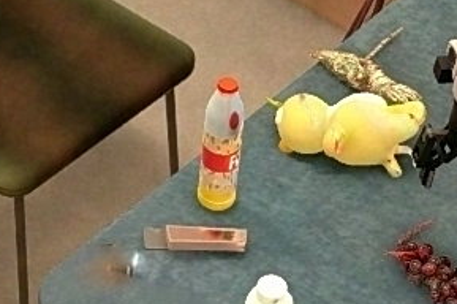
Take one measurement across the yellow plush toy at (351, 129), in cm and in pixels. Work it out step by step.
Actual size ~ 21.3 cm
Edge pixels: (273, 117), (406, 139)
Apparent size = sqrt((406 - 273)**2 + (139 - 117)**2) = 135 px
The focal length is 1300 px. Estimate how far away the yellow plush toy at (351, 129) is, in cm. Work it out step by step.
Depth = focal length * actual size / apparent size = 1300 * 21.3 / 135 = 205.1 cm
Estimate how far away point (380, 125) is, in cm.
198.2
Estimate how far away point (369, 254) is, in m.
1.953
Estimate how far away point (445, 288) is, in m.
1.897
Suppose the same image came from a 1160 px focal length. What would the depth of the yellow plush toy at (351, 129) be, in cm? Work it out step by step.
Depth = focal length * actual size / apparent size = 1160 * 21.3 / 135 = 183.0 cm
